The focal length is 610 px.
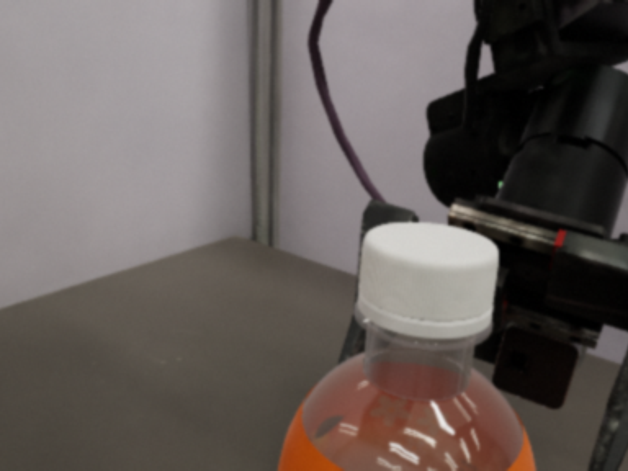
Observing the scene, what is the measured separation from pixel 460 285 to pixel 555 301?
0.164 meters

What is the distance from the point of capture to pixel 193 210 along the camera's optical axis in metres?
0.734

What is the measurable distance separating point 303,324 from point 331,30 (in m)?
0.338

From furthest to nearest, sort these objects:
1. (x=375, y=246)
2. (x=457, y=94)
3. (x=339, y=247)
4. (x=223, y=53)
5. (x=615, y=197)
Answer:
(x=339, y=247)
(x=223, y=53)
(x=457, y=94)
(x=615, y=197)
(x=375, y=246)

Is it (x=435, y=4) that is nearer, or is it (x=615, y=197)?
(x=615, y=197)

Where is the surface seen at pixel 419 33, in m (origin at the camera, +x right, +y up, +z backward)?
(0.108, 0.207, -0.620)

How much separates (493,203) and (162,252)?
52.7 centimetres

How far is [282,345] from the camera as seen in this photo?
529mm

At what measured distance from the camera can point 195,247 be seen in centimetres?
74.8

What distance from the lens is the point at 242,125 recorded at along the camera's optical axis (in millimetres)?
761

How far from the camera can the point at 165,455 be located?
393 mm

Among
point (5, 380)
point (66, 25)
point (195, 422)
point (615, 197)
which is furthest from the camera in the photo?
point (66, 25)

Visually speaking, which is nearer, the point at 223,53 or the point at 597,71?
the point at 597,71

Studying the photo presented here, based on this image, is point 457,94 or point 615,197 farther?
point 457,94

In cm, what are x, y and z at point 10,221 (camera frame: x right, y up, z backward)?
(-27.7, 1.3, -57.0)

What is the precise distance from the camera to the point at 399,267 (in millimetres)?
123

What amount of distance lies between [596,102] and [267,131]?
50.5cm

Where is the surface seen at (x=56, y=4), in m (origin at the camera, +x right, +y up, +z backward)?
(-0.229, 0.206, -0.554)

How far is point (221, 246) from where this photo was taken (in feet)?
2.481

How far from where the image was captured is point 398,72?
25.46 inches

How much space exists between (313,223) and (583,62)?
1.615ft

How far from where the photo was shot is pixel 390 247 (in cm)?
12.7

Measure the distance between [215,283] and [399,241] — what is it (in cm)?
53.3
